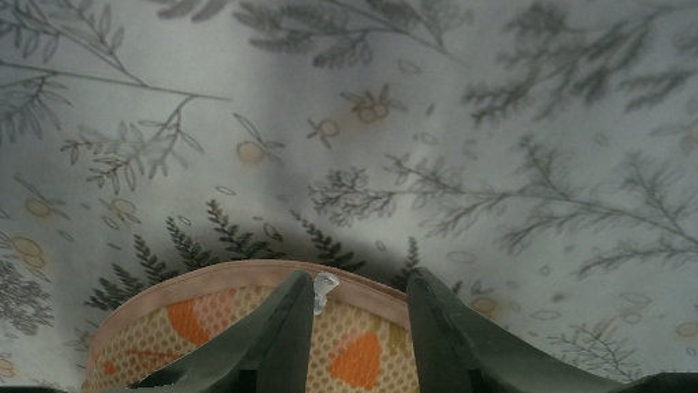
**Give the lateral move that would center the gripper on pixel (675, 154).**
Right by 9.5 cm

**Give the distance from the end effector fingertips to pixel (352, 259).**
3.8 cm

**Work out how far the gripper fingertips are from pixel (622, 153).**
8.6 cm

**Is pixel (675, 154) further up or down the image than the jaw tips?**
Up

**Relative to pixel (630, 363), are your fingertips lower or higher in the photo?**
Higher

